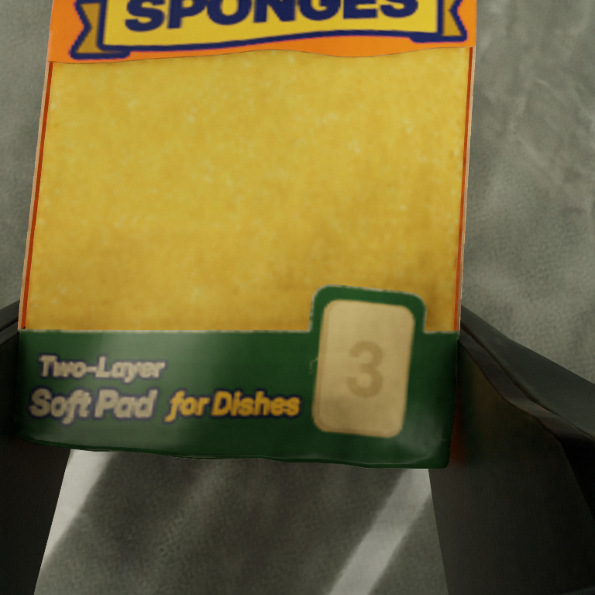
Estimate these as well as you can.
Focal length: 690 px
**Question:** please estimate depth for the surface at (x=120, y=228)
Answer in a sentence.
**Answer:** Seen from the camera, the surface at (x=120, y=228) lies at a depth of 11.0 cm.

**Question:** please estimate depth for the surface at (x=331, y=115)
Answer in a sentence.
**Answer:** Seen from the camera, the surface at (x=331, y=115) lies at a depth of 11.3 cm.

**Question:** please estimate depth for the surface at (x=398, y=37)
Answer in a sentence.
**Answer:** Seen from the camera, the surface at (x=398, y=37) lies at a depth of 11.5 cm.

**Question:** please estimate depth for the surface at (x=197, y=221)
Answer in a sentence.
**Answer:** Seen from the camera, the surface at (x=197, y=221) lies at a depth of 11.1 cm.

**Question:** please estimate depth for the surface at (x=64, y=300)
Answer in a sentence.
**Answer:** Seen from the camera, the surface at (x=64, y=300) lies at a depth of 11.0 cm.

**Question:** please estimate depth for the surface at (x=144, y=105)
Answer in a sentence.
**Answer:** Seen from the camera, the surface at (x=144, y=105) lies at a depth of 11.2 cm.

